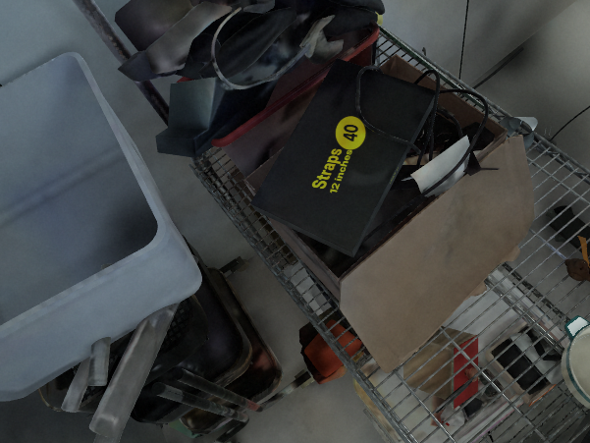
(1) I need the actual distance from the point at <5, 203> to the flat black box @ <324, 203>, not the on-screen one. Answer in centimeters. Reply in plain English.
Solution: The real-world distance between the point at <5, 203> and the flat black box @ <324, 203> is approximately 65.7 cm.
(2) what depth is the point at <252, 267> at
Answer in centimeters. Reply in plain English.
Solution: The point at <252, 267> is at a depth of 168.9 cm.
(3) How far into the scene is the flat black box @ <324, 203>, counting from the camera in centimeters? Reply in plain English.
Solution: The distance from the camera to the flat black box @ <324, 203> is 62.8 cm.
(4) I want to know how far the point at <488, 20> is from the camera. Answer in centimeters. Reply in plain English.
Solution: The depth at the point at <488, 20> is 157.1 cm.
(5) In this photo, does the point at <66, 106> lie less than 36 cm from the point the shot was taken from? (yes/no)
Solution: No.
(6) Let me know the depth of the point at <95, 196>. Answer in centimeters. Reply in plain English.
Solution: The depth at the point at <95, 196> is 91.5 cm.
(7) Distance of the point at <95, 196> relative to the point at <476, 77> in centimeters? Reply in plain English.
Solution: The point at <476, 77> and the point at <95, 196> are 147.7 cm apart.
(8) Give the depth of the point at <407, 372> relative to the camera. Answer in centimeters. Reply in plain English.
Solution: The point at <407, 372> has a depth from the camera of 94.5 cm.
